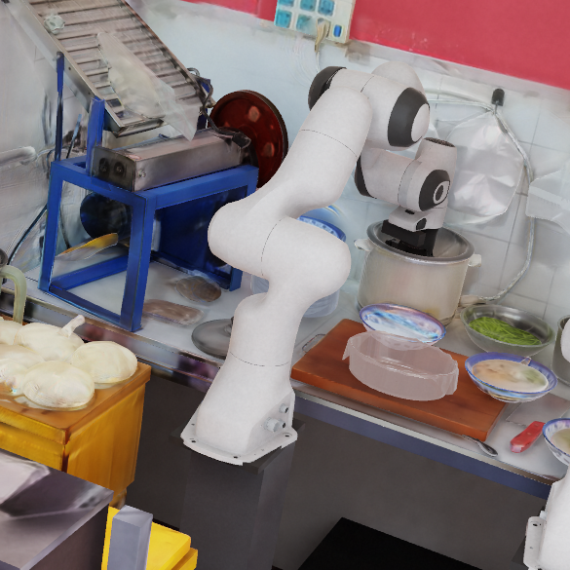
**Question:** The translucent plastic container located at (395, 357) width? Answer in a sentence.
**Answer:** For the translucent plastic container located at (395, 357), the width is 22 cm.

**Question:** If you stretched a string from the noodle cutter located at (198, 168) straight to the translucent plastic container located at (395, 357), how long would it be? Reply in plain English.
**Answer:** Straight-line distance, the noodle cutter located at (198, 168) to the translucent plastic container located at (395, 357): 55 cm.

